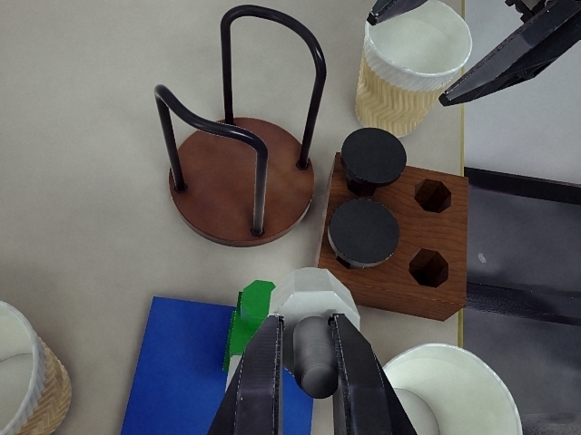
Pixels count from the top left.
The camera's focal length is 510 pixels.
Question: how about the black flat-topped peg seen at (375, 162), is it farther than 6 in from the camera
True or false?
Answer: true

Question: Which has the larger depth value, the wire holder seen at (241, 200) or the point at (547, 405)?
Answer: the point at (547, 405)

Question: Is distance camera to the point at (565, 367) smaller than 30 in? True or false?
Answer: false

Question: camera to the point at (67, 22) distance pls
Answer in inches.
Answer: 16.9 in

Question: i need the depth for the point at (128, 327)
Answer in inches.
Answer: 12.7 in

